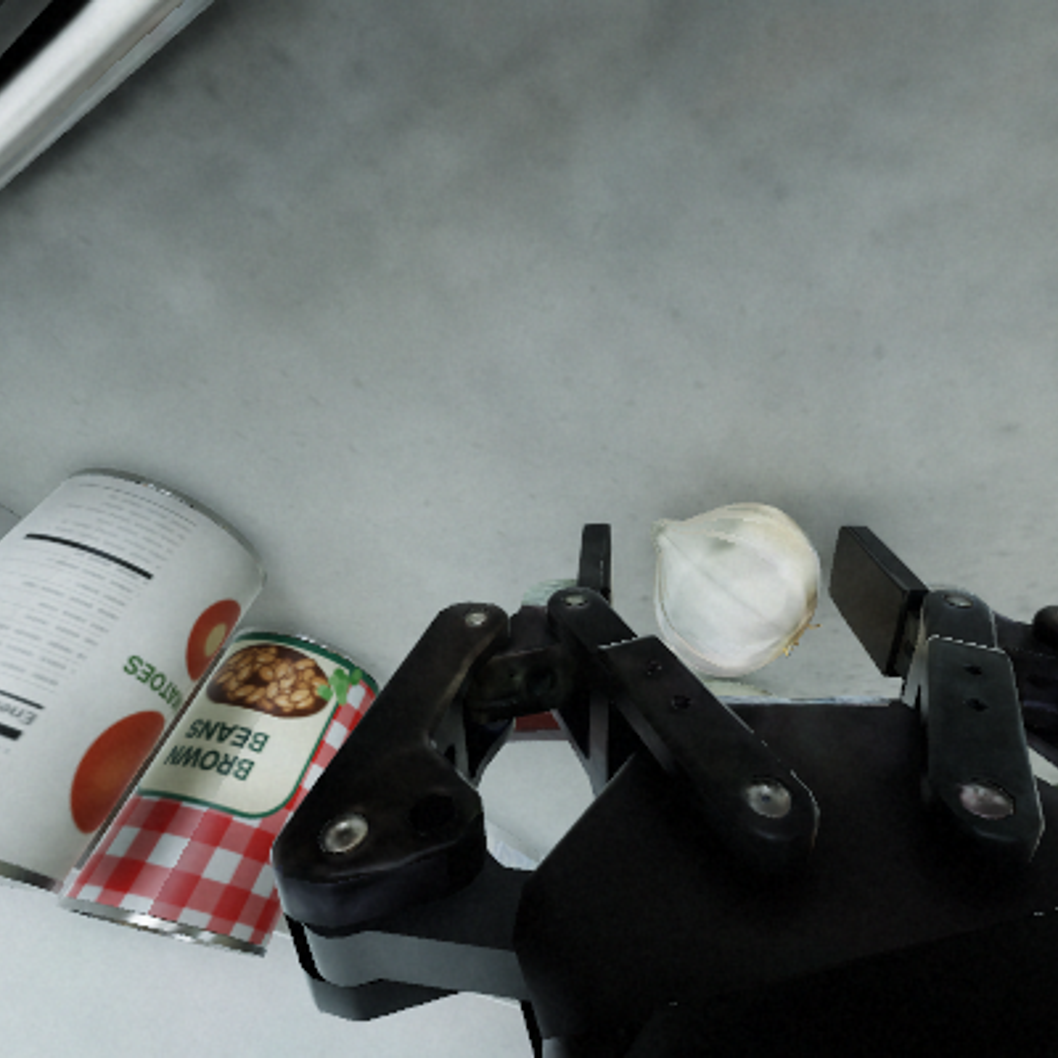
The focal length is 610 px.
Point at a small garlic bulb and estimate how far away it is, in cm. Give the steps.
Position in the image: (763, 607)
Edge pixels: (733, 505), (739, 676)
Size in the image = √((739 − 733)² + (676 − 505)²) = 171 px
True size ≈ 4.4 cm
Depth = focal length × true size ÷ size in the image = 610 × 4.4 ÷ 171 = 15.7 cm
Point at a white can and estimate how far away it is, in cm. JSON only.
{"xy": [35, 662], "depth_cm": 16.8}
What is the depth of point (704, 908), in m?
0.065
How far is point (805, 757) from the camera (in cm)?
8.5
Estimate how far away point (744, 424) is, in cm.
14.8
